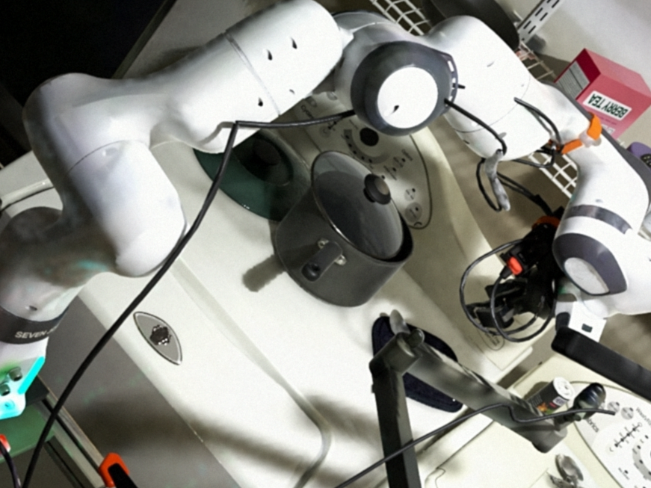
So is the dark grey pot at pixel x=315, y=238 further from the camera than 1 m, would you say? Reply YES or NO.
YES.

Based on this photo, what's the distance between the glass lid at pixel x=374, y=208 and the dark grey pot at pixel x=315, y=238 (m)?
Around 0.11 m.

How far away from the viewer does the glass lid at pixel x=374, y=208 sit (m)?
Around 1.97 m.

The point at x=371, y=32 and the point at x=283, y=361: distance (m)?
Around 0.57 m.

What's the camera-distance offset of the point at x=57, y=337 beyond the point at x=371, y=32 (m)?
Around 0.41 m.

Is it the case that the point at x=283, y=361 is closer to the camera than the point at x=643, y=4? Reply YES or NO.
YES.

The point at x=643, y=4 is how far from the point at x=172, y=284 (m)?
Around 0.98 m.

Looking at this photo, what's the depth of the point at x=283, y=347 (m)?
Around 1.85 m.

